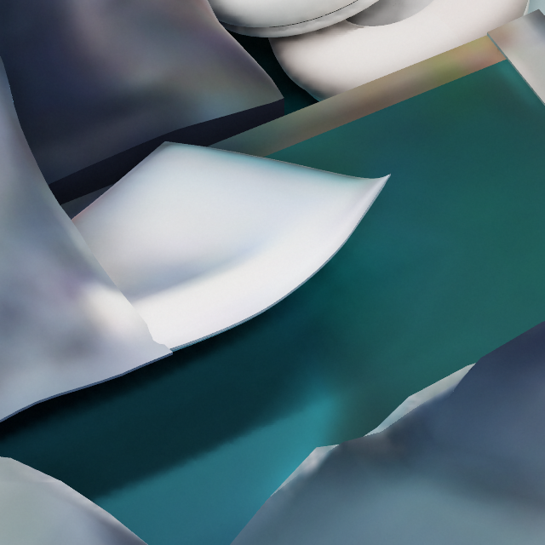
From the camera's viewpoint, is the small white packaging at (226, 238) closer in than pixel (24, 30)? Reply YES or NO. YES.
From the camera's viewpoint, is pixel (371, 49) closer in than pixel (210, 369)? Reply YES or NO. NO.
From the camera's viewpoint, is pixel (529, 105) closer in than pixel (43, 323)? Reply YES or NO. NO.
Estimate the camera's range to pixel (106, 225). About 20.1 inches.
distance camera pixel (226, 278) About 18.7 inches.
